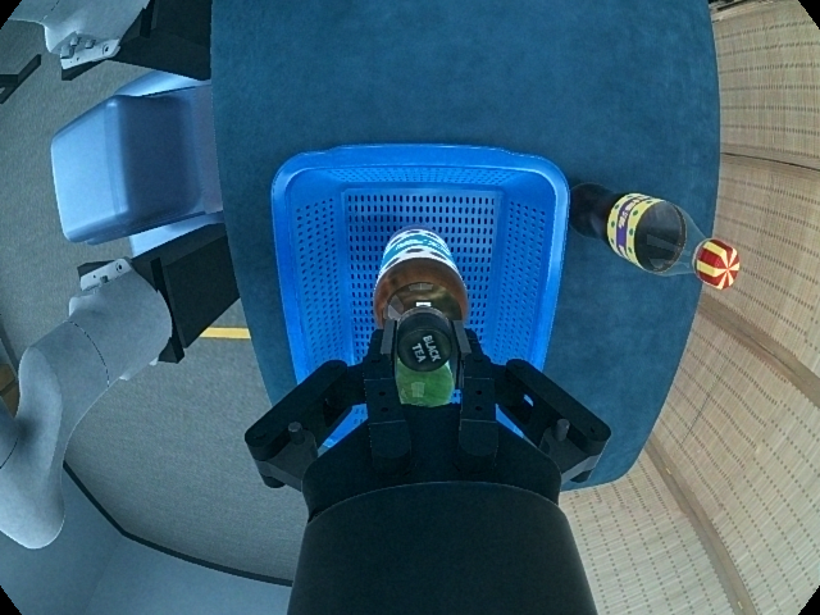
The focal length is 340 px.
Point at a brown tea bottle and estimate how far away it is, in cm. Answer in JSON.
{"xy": [420, 249], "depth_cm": 24.0}
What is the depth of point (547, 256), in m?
0.298
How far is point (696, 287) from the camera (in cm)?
41.5
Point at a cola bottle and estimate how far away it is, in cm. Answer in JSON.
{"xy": [643, 229], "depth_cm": 21.7}
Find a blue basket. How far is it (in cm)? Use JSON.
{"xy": [338, 183], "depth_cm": 35.9}
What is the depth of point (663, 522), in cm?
68.2
